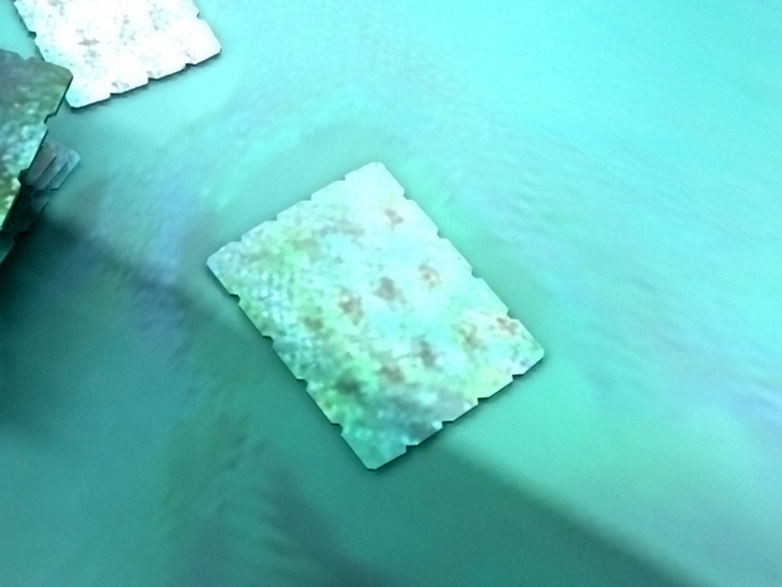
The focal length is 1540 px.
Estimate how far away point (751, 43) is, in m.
0.955
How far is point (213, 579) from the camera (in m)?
0.757
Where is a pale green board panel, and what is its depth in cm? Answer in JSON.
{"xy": [420, 310], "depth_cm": 83.8}
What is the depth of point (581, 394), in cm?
82.3
